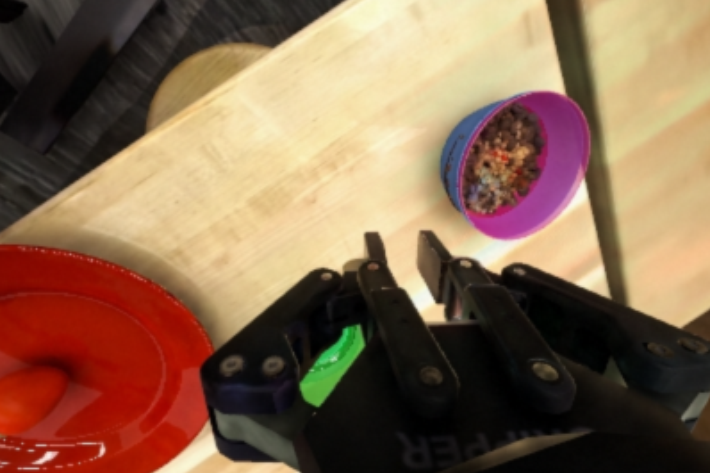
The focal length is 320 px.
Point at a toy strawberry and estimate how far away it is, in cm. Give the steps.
Position in the image: (11, 397)
Opposite edges: (1, 377), (43, 419)
Span in pixels = sqrt((43 - 1)^2 + (419 - 377)^2) = 59 px
Actual span ≈ 4.3 cm
Depth = focal length * actual span / span in pixels = 320 * 4.3 / 59 = 23.3 cm
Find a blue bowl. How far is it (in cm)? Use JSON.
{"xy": [466, 129], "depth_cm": 25.2}
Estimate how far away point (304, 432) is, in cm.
6.5
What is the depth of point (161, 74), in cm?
100.5
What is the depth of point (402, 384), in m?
0.07
